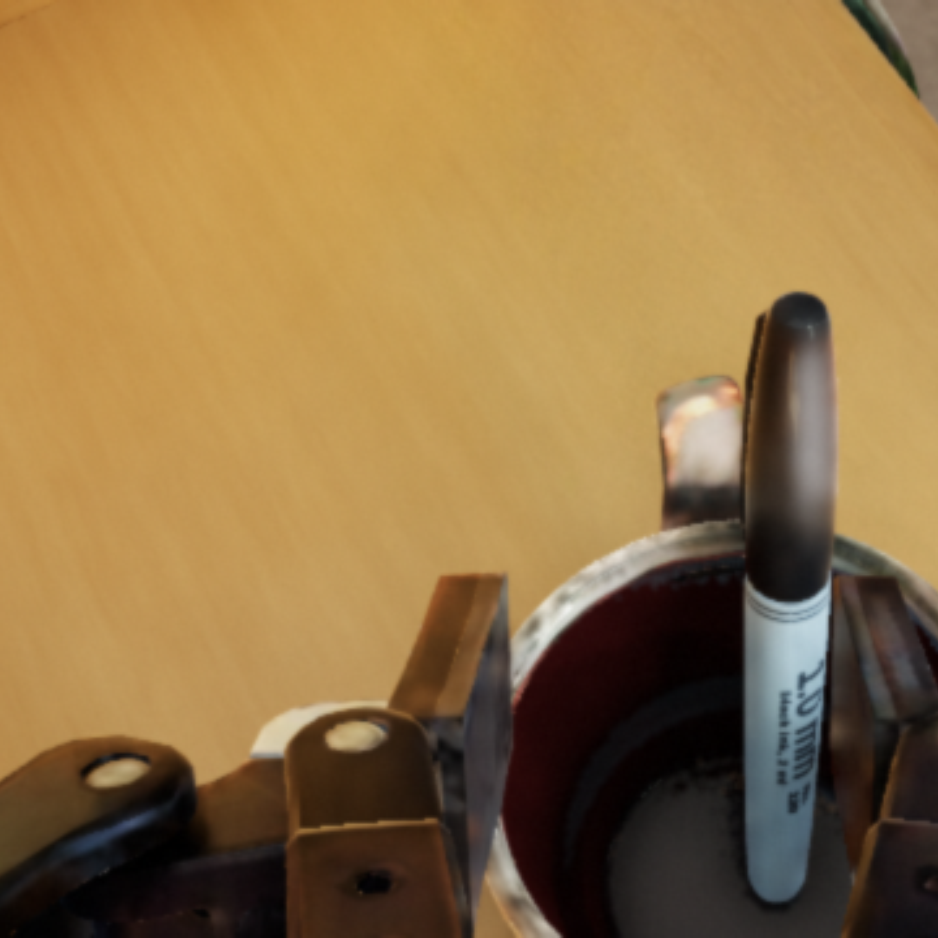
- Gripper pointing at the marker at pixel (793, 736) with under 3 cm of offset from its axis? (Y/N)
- N
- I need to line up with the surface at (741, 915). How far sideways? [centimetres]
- 1.2 cm to the right
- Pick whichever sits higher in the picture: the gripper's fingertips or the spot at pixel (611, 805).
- the gripper's fingertips
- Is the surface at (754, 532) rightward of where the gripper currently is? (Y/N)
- Y
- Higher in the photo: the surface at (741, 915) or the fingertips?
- the fingertips
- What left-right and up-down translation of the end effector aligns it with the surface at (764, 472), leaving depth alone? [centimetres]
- 1.2 cm to the right / 0.8 cm up
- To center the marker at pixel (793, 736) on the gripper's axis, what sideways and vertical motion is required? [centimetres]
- 1.8 cm to the right / 4.3 cm down
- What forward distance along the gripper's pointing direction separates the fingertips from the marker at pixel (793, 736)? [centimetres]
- ~6.5 cm
